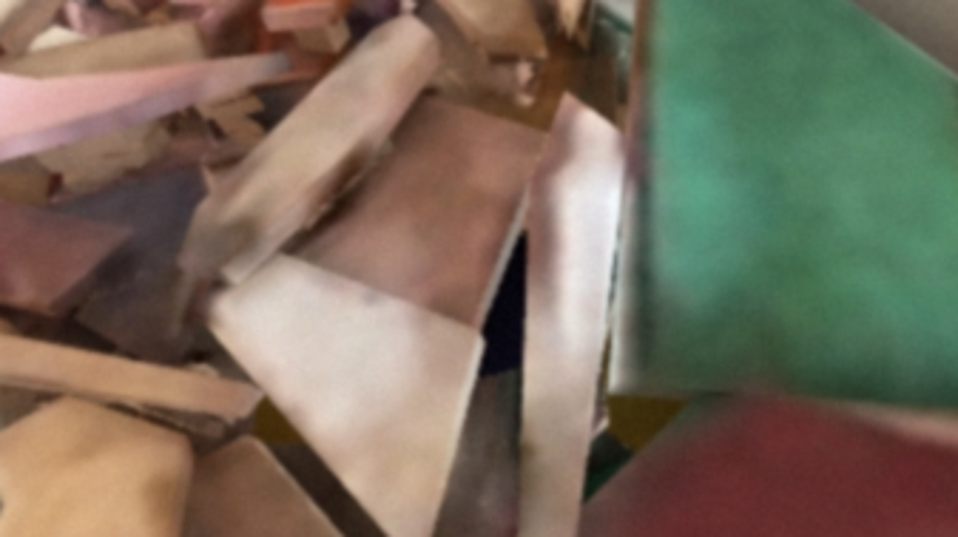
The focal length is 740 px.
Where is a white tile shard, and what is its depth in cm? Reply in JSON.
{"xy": [407, 379], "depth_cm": 10.8}
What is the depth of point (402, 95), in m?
0.126
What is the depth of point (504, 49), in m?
0.139
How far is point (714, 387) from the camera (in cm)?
9.1
